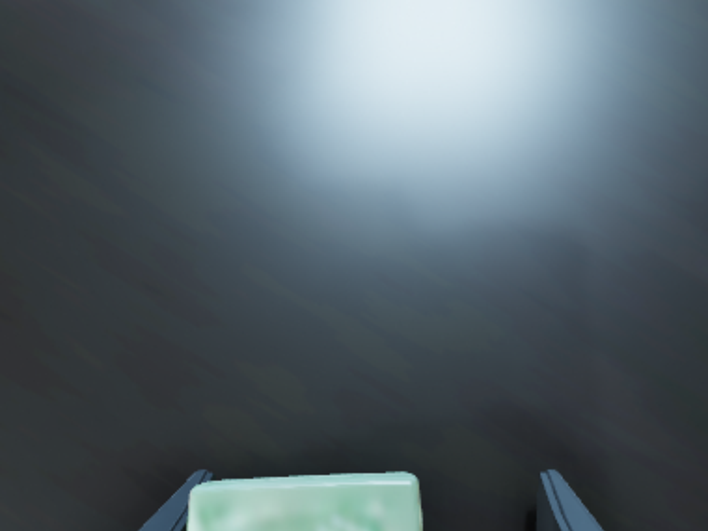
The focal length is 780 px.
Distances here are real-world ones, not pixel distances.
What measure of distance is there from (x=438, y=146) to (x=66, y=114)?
67mm

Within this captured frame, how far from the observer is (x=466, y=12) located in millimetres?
150

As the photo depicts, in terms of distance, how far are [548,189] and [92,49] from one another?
0.09m

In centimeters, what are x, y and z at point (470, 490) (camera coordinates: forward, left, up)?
(12.8, -1.9, -3.7)

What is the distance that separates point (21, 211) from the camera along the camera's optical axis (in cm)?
14.2

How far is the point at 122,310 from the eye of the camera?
137 mm

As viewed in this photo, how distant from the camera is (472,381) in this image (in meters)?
0.13

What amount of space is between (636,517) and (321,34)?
10.3 centimetres

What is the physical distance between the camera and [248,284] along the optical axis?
0.451ft

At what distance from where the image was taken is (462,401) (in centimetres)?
13.2

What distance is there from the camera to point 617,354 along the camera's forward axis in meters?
0.13

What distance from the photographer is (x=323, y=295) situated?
0.14 meters

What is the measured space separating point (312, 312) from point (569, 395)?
4.6 centimetres

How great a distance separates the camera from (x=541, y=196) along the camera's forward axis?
0.14 metres

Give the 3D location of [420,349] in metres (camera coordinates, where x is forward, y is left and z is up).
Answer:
(0.134, -0.012, -0.014)

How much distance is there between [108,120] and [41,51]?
0.02 m

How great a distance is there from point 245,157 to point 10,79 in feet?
0.15

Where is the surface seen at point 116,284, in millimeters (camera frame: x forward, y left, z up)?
(138, 40, -3)
